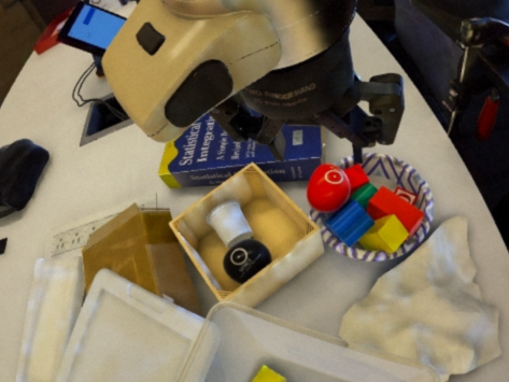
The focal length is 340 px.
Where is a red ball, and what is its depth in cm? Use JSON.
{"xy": [324, 197], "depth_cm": 36.5}
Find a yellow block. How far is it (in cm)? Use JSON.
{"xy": [385, 231], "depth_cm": 33.9}
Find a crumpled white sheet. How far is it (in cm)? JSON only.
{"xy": [443, 335], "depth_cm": 29.7}
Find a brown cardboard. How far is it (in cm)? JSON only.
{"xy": [139, 239], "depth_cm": 40.7}
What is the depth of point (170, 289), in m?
0.369
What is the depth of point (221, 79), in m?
0.127
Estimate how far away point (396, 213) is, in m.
0.353
